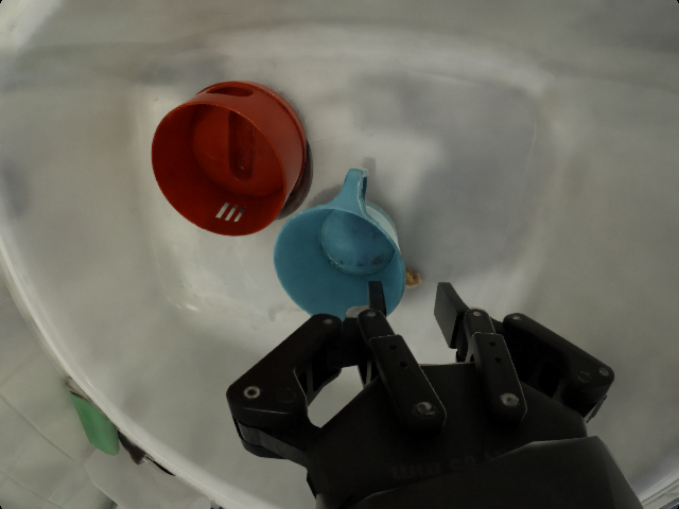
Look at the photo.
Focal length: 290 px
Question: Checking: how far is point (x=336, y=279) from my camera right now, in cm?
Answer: Around 25.6 cm.

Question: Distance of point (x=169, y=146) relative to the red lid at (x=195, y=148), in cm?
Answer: Around 3.7 cm.

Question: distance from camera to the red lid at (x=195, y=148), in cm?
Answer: Around 24.4 cm.

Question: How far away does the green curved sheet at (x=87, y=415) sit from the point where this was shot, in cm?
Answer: Around 26.8 cm.

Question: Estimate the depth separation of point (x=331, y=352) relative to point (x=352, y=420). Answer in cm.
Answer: Around 4.3 cm.

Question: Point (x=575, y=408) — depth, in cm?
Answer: Around 6.5 cm.

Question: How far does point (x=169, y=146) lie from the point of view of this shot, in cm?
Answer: Around 21.0 cm.

